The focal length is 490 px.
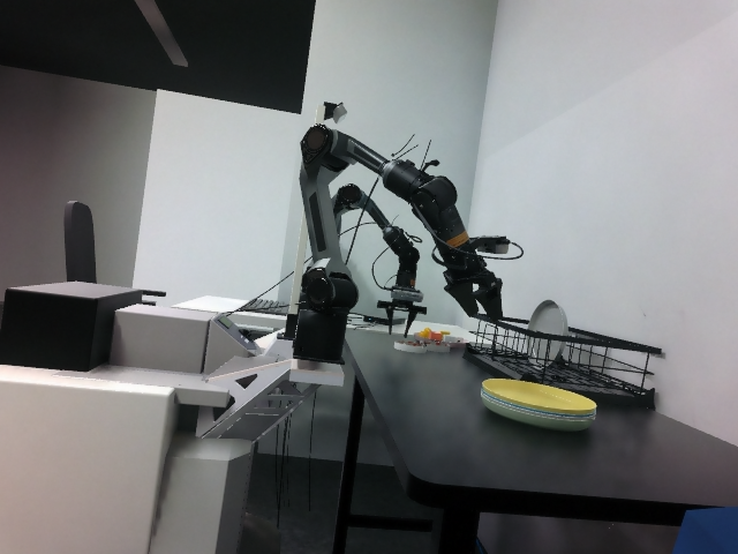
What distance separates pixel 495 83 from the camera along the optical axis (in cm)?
231.6

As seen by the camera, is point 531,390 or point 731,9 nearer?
point 531,390

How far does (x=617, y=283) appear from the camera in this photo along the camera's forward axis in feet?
4.01

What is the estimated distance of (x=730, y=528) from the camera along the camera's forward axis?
27.2 cm

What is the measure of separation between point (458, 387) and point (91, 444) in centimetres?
70.2

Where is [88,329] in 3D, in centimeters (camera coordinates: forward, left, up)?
(98.7, 56.4, -10.5)

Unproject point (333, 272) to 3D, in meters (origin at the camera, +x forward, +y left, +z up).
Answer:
(0.939, 0.067, 0.008)

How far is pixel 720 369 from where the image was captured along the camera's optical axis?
0.90 m

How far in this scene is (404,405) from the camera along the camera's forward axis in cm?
78.9

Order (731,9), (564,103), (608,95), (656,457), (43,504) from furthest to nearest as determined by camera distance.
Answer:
1. (564,103)
2. (608,95)
3. (731,9)
4. (43,504)
5. (656,457)

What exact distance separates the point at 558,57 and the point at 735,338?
1.20 m

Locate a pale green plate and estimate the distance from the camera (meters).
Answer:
(559,426), 0.746 meters

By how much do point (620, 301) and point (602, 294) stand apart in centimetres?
7.9

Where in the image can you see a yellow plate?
(531, 391)

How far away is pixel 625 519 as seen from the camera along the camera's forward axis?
528 millimetres

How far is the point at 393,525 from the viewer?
5.342 ft

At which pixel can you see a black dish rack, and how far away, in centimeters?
[610, 339], 120.9 centimeters

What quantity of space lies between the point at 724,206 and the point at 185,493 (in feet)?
3.87

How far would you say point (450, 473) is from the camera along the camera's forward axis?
1.749 feet

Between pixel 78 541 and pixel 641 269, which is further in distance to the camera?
pixel 641 269
